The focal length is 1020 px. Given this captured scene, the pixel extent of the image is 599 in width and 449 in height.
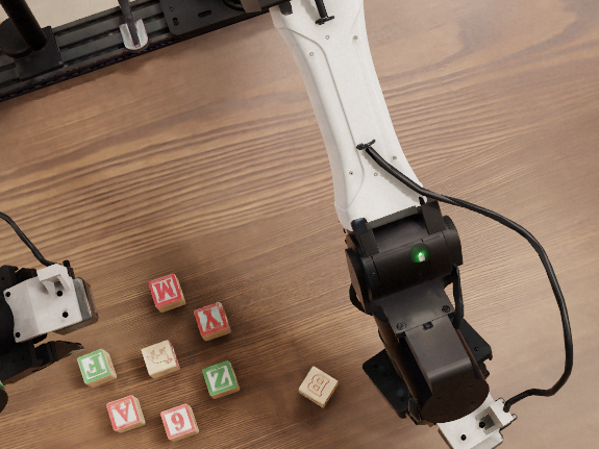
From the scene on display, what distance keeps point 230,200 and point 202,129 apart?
0.299ft

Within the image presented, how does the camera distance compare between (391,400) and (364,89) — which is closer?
(364,89)

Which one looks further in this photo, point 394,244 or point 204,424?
point 204,424

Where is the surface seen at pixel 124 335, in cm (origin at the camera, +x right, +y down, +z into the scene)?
(-19.0, 12.1, 109.4)

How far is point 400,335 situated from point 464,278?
314mm

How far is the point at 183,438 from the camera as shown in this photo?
1.060 metres

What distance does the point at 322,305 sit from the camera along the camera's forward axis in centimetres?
109.7

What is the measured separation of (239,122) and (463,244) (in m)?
0.284

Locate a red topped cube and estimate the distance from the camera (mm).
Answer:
(185, 423), 1037 mm

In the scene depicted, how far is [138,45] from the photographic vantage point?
1.153 meters

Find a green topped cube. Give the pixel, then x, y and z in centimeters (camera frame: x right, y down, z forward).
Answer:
(222, 372), at (-8.0, 15.4, 105.0)

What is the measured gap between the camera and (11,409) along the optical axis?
1.075 meters

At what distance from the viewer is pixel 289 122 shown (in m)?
1.156

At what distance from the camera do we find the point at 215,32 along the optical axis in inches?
46.81

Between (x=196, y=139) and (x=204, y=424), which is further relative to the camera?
(x=196, y=139)

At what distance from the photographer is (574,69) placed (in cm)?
116.3

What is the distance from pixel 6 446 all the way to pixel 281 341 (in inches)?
12.43

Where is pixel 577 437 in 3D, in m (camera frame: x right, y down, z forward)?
(0.282, 0.216, 1.053)

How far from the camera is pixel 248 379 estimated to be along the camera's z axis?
1077 millimetres
